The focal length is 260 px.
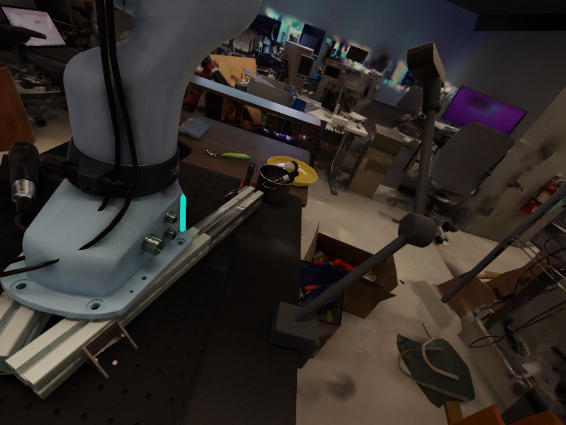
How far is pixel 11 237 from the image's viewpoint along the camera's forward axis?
388 mm

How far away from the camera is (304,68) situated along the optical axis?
7.878 ft

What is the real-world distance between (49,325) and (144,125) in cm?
26.4

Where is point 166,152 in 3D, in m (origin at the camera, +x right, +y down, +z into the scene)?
(-0.141, -0.073, 0.309)

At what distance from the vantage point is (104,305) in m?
0.287

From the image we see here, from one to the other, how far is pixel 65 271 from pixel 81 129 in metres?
0.150

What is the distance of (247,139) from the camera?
3.418ft

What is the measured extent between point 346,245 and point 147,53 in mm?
1315

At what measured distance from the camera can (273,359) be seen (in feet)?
1.184

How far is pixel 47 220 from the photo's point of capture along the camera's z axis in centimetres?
27.3

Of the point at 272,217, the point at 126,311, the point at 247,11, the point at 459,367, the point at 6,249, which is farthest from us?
the point at 459,367

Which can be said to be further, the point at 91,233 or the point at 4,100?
the point at 4,100

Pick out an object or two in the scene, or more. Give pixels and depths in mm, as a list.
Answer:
- blue towel (194,129): 936 mm

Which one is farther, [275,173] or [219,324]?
[275,173]

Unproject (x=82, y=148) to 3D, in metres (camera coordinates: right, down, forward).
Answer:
(-0.215, -0.069, 0.275)

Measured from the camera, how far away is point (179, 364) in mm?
312

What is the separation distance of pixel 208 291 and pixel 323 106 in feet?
7.793

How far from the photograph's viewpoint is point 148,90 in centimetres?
25.0
